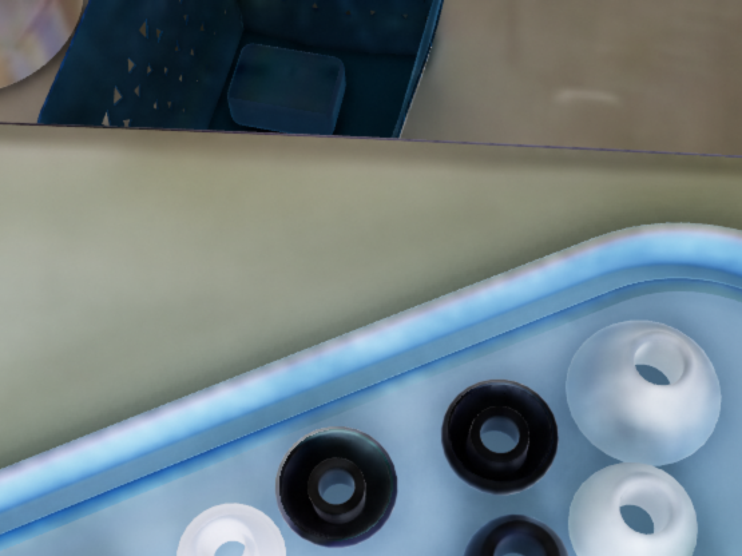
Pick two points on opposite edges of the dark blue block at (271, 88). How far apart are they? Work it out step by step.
Actual span ≈ 10.3 cm
Edges: (231, 81), (341, 100)
Span in pixels = sqrt((341 - 231)^2 + (100 - 81)^2) = 112 px
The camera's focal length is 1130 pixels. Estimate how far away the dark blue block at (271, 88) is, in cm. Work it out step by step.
Depth = focal length * actual span / span in pixels = 1130 * 10.3 / 112 = 103.9 cm
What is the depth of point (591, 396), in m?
0.14
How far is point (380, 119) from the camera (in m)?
1.08
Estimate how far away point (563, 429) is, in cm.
14.0
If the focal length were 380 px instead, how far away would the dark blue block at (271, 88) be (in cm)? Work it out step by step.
Depth = focal length * actual span / span in pixels = 380 * 10.3 / 112 = 34.9 cm
